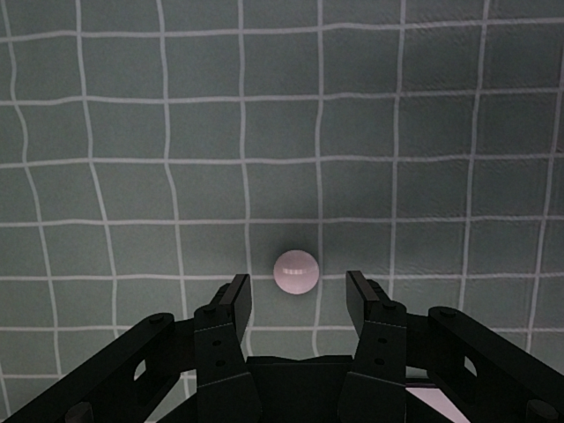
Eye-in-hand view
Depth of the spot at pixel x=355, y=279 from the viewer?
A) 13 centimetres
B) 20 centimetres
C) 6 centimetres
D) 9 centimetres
A) 13 centimetres
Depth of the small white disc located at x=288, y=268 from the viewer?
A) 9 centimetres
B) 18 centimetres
B) 18 centimetres
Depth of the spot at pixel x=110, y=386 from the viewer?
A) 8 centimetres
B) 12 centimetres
A) 8 centimetres
